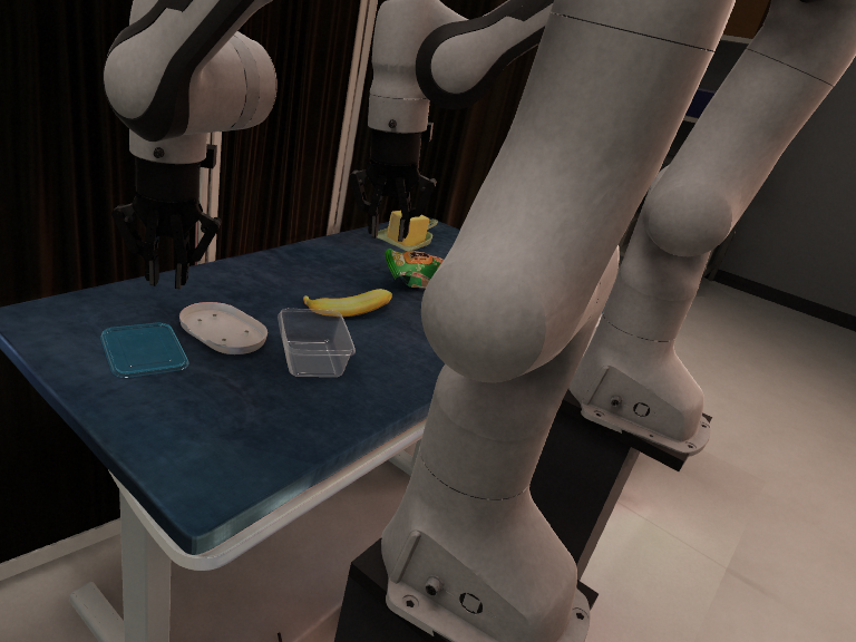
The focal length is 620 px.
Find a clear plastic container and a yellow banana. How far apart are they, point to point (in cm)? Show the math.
Clear plastic container: at (329, 354), depth ≈ 93.5 cm
Yellow banana: at (373, 301), depth ≈ 117.2 cm
Gap across the image ≈ 11.7 cm
Depth gap = 117.2 - 93.5 = 23.7 cm
Straight-line distance = sqrt(gap across the image^2 + depth gap^2) = sqrt(11.7^2 + 23.7^2) = 26.4 cm
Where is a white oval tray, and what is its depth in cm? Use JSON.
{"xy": [202, 322], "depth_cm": 106.2}
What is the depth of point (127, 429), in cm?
79.6
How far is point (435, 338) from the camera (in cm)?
44.4
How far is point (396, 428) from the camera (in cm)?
90.5
